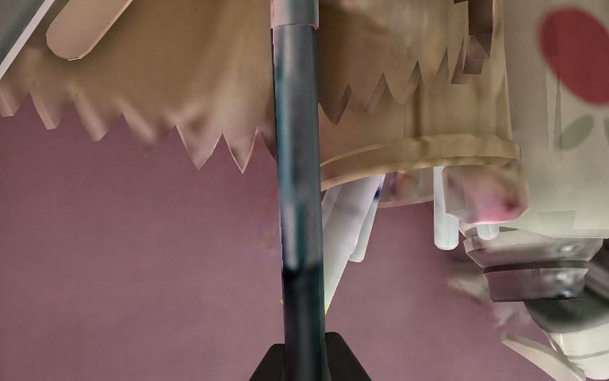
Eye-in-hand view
Prompt: What is the lateral distance, with direction, from the gripper tips to the standing stick at <87, 28> in centimeters? Answer in JSON. Count right as positive.
Response: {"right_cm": -4.3}

Prompt: how far ahead of the gripper tips is the standing stick at <87, 28> along its axis
I need it in centimeters. Answer in JSON.
Response: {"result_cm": 1.4}

